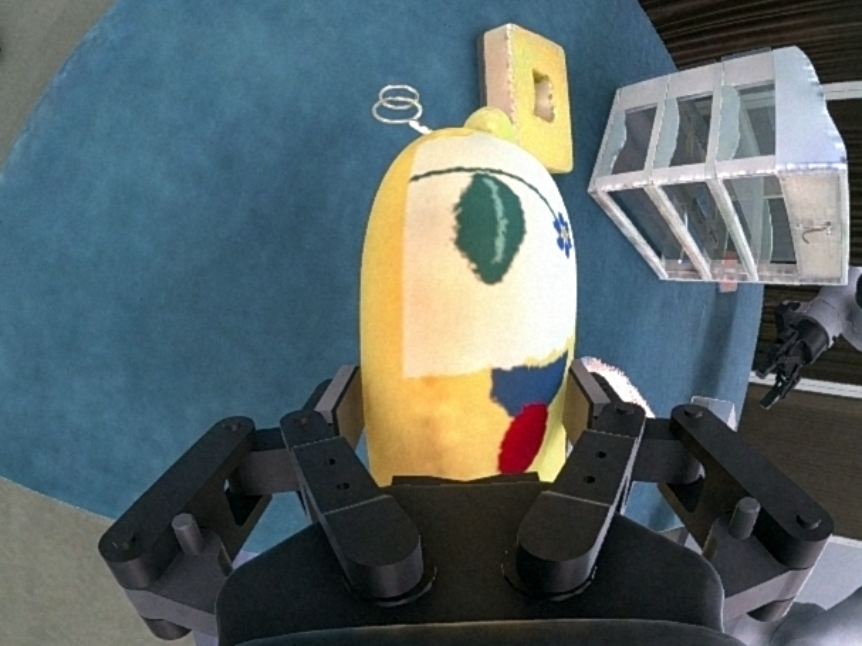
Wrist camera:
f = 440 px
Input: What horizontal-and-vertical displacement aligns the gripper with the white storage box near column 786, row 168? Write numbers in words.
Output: right by two hundred forty-six millimetres, up by one hundred millimetres
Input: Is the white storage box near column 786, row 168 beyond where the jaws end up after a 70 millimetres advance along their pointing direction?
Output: yes
